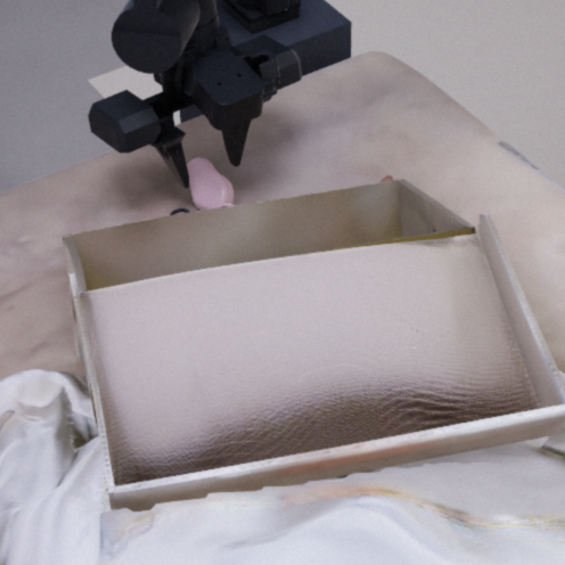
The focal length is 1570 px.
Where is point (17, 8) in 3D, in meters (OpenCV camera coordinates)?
(-0.422, -0.437, 2.505)

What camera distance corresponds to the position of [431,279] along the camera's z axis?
1.11 meters

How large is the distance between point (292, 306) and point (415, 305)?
86 millimetres

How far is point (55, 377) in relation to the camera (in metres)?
1.20

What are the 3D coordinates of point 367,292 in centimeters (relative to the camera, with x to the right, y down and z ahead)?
(5.9, 0.7, 109.6)

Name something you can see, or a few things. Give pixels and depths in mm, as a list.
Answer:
- cardboard box (353, 294): 1094 mm

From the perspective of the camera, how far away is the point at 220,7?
1.68m

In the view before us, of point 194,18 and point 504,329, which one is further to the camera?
point 194,18

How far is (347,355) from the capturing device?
106.2 centimetres

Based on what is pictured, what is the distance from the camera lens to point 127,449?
40.28 inches

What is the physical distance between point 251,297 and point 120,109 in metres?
0.30

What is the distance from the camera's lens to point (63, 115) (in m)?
2.29

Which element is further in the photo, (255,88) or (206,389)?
(255,88)

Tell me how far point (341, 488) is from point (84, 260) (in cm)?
39.2

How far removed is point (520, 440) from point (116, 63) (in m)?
1.48

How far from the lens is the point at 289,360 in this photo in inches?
41.69

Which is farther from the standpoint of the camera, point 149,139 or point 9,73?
point 9,73

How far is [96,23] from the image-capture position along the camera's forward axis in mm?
2469
